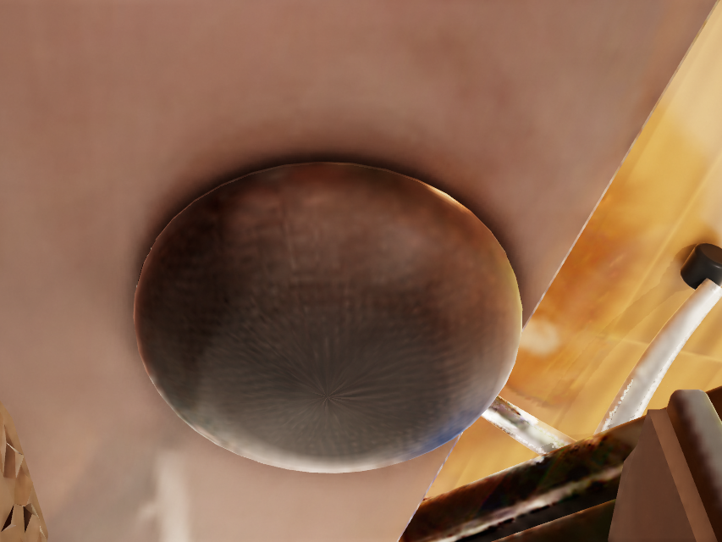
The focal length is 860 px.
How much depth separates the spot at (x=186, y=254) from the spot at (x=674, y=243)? Around 925 mm
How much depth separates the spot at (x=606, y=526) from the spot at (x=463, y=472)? Around 612 mm
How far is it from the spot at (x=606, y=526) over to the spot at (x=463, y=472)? Around 621 mm
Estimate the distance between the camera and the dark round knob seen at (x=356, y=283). Around 105 mm
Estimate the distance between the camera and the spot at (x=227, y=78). Around 103 mm
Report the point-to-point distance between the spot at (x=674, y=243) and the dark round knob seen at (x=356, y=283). Around 1001 mm
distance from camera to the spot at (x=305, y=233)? Around 104 mm
